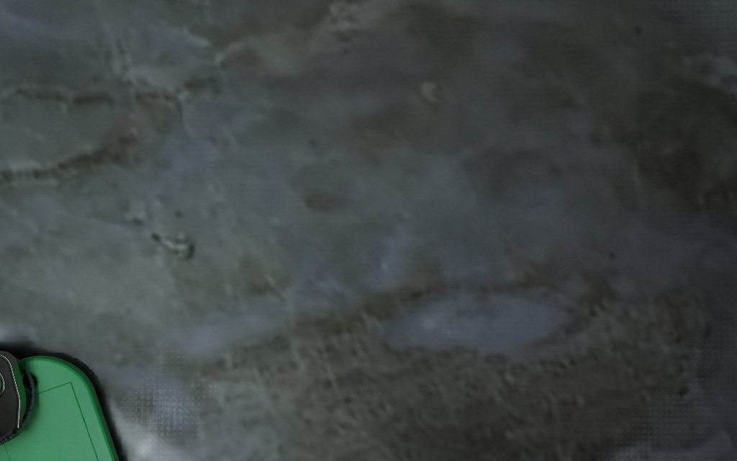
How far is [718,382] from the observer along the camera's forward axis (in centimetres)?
16.4

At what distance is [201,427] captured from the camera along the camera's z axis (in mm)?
156

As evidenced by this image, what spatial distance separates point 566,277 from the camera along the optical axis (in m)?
0.162

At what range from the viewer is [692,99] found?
6.46 inches

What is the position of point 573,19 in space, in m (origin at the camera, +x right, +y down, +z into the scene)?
(0.044, -0.045, 0.162)

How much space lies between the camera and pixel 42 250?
0.503 feet

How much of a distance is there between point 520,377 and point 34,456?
99 mm

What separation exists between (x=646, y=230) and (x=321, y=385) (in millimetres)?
76

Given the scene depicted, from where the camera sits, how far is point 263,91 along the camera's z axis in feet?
0.515

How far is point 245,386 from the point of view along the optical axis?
156 mm

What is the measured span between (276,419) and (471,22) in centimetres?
9.2

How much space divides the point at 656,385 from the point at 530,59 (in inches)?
2.93

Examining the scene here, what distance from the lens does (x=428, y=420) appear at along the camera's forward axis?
15.9cm

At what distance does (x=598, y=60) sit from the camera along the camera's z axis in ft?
0.534

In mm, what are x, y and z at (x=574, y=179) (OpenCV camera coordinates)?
(44, -11, 162)

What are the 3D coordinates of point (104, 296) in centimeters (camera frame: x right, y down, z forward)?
(-5.3, 1.3, 15.4)
